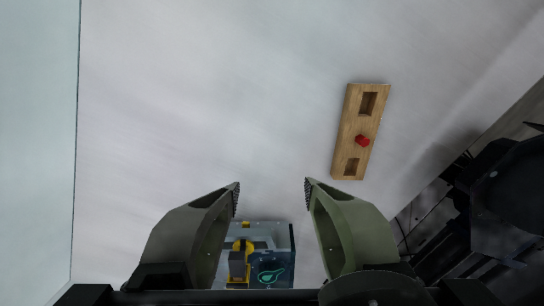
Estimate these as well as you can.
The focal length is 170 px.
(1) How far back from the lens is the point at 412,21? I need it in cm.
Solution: Approximately 27.0cm.
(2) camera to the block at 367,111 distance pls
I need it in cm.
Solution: The block at 367,111 sits about 31.6cm away.
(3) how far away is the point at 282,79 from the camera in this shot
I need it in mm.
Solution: The camera is 303mm from the point at 282,79.
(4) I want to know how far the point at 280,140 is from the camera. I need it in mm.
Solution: The camera is 351mm from the point at 280,140.
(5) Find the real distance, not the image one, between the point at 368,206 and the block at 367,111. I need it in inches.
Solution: Roughly 11.2in.
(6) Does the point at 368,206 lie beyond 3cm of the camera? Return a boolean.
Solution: true
